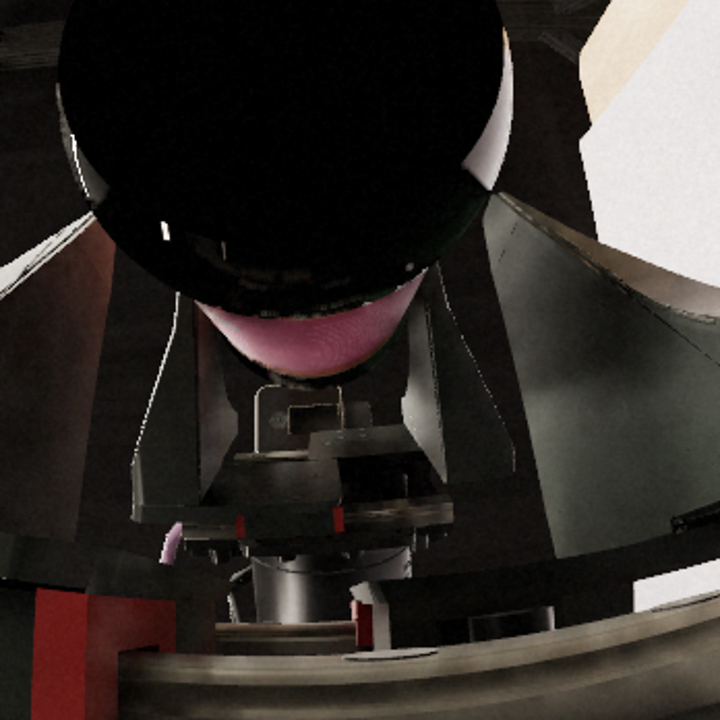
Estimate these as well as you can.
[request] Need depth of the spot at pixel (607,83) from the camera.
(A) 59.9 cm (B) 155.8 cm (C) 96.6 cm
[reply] A
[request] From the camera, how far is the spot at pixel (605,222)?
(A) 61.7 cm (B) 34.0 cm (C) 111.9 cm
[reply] A
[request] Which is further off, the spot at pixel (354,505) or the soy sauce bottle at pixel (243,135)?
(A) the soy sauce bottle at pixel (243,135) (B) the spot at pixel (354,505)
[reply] B
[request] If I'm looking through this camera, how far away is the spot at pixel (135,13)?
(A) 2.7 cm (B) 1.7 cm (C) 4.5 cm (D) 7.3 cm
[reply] D
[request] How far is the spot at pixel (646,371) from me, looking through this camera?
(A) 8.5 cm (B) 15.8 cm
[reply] A
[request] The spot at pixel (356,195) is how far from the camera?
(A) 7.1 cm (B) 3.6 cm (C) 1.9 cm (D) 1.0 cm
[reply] A
